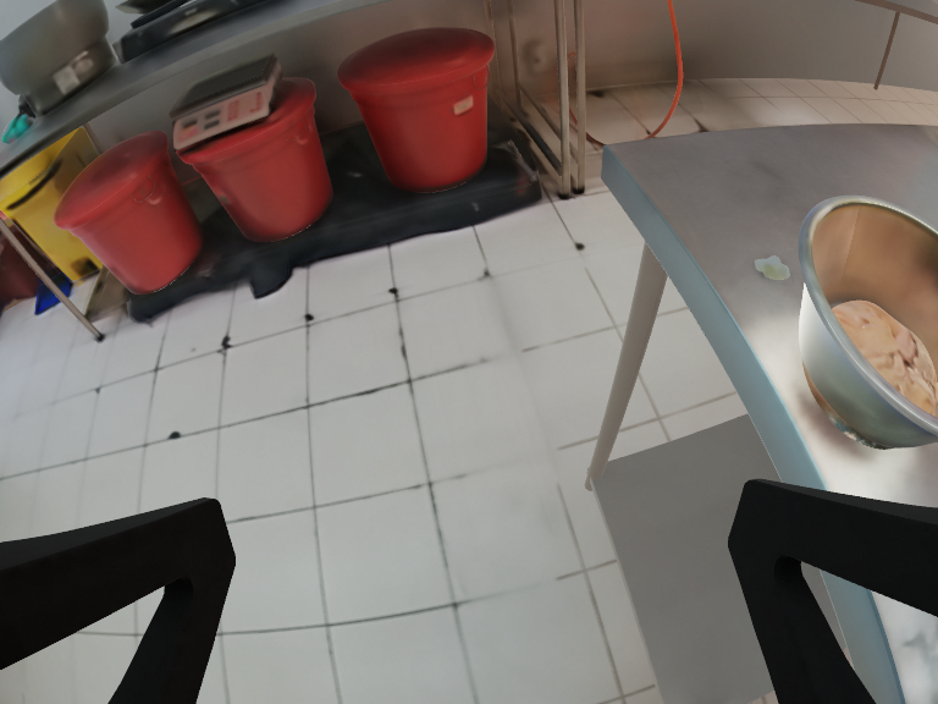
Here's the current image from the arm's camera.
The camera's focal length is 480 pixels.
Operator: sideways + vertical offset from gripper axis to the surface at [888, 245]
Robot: right by 286 mm, up by 53 mm
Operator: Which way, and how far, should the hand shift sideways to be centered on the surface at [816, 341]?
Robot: right by 185 mm
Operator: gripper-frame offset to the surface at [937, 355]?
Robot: right by 322 mm, down by 16 mm, forward by 151 mm
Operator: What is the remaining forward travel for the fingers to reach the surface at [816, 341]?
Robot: 145 mm
